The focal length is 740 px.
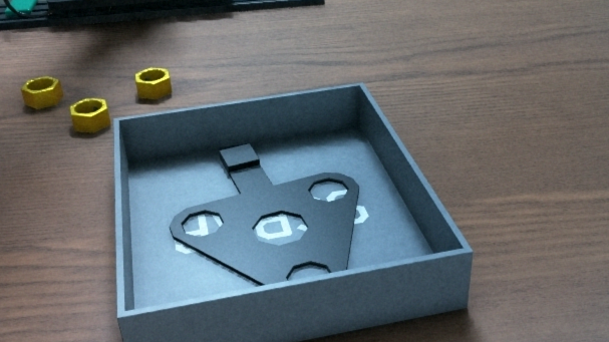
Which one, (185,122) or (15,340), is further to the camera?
(185,122)

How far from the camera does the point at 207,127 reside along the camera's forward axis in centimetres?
55.8

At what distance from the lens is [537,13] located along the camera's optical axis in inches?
30.60

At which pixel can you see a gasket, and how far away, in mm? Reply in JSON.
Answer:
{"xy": [239, 242], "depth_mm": 468}

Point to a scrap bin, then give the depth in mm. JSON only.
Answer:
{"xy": [158, 179], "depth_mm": 537}

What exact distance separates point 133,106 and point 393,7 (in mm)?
321

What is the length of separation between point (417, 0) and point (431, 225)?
17.23 inches

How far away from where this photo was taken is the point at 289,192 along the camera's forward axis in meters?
0.511

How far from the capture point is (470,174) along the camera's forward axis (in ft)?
1.758

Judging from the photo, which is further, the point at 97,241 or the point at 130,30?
the point at 130,30

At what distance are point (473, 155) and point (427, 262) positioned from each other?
181 mm

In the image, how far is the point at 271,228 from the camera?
1.584 feet

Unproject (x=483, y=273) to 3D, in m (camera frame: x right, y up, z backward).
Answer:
(0.108, -0.062, -0.447)

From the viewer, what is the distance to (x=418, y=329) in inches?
16.20

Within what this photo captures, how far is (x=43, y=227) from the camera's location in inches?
19.92

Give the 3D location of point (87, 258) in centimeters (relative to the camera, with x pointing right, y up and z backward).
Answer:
(-13.9, -5.6, -47.6)

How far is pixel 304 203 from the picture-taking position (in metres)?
0.499

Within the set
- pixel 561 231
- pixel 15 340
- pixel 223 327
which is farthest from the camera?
pixel 561 231

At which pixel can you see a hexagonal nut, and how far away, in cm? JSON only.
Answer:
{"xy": [147, 83], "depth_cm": 64.5}

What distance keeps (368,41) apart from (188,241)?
1.137 feet
